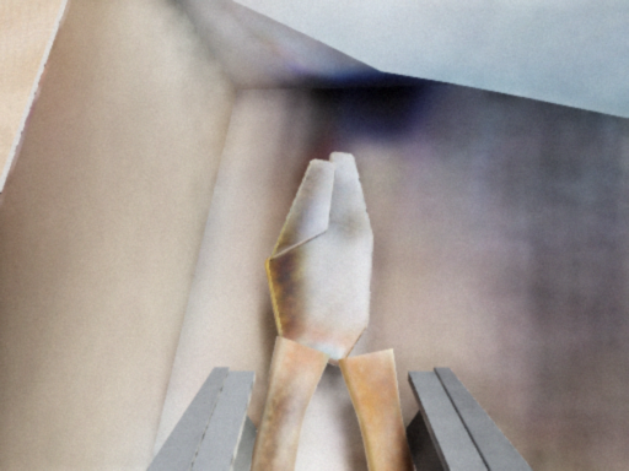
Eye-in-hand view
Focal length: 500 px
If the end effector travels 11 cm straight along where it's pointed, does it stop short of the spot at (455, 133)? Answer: No
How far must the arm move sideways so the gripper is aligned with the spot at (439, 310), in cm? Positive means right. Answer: 3.7
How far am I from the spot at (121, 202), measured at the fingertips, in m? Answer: 0.085
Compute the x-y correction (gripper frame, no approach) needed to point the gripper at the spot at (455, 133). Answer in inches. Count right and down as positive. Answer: 1.8, -3.1
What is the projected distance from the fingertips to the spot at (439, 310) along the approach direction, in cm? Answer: 2.2
